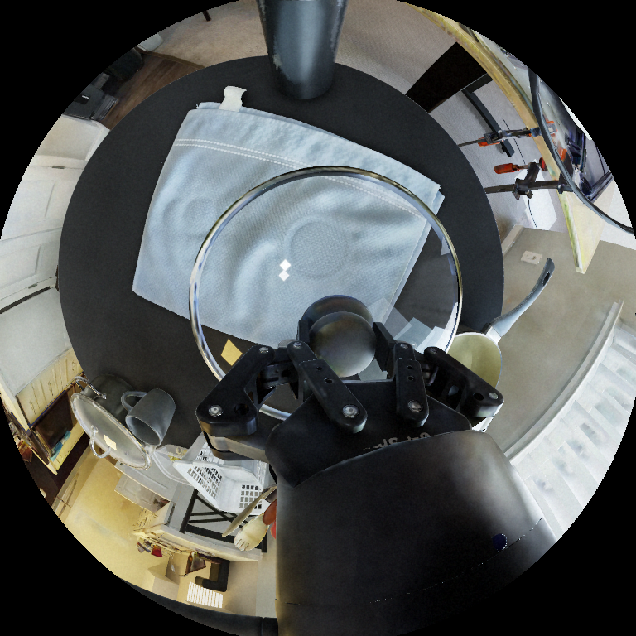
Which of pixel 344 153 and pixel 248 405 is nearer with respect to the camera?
pixel 248 405

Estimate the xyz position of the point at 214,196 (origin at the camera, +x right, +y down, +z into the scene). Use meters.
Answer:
(-0.145, -0.171, 0.264)

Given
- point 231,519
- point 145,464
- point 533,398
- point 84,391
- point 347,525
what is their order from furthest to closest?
point 231,519 > point 533,398 > point 145,464 > point 84,391 > point 347,525

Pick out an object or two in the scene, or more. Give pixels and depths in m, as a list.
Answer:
- gray mug (152, 403): 0.341 m
- slotted light wooden utensil (253, 529): 0.266 m
- white plastic basket (232, 492): 0.492 m
- silver cooking pot (113, 387): 0.339 m
- light wooden spoon (234, 524): 0.200 m

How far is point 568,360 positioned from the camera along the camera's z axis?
0.43m

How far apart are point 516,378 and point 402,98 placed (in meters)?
0.93

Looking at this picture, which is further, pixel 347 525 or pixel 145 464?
pixel 145 464

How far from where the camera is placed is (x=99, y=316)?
32.0 cm

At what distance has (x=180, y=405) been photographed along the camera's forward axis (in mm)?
409

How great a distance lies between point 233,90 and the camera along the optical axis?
19.1 cm

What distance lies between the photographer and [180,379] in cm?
38.2

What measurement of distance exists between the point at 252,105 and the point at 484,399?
41.2 centimetres

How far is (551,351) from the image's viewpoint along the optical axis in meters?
0.51

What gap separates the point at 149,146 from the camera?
0.716 ft

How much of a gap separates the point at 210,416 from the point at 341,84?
0.42 m

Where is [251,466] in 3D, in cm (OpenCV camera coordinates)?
(-13.0, 29.1, 36.2)

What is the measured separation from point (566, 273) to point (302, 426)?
1.25m

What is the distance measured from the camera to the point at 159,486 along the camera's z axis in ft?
2.70
